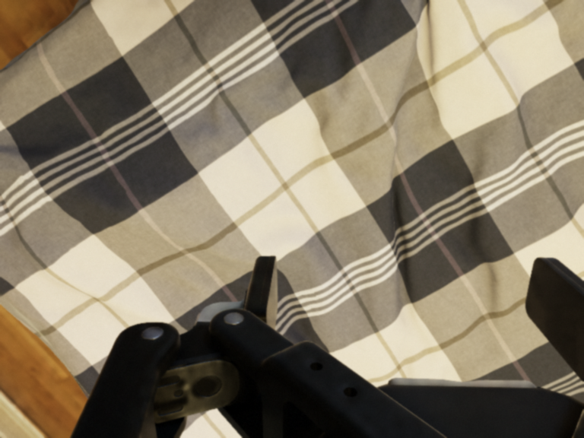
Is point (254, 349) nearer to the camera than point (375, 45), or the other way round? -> Depth-wise, of point (375, 45) and point (254, 349), the nearer is point (254, 349).
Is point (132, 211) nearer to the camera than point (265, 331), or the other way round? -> Of point (265, 331) and point (132, 211), the one in front from the camera's view is point (265, 331).
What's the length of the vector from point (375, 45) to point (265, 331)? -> The Euclidean distance from point (375, 45) to point (265, 331) measures 44.0 cm.
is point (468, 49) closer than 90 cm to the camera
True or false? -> True.
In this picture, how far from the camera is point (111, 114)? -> In this image, the depth of point (111, 114) is roughly 51.1 cm.
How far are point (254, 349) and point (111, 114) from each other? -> The 3D distance between point (254, 349) and point (111, 114) comes to 48.1 cm.
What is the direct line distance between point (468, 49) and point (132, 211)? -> The straight-line distance between point (468, 49) and point (132, 211) is 40.6 cm.
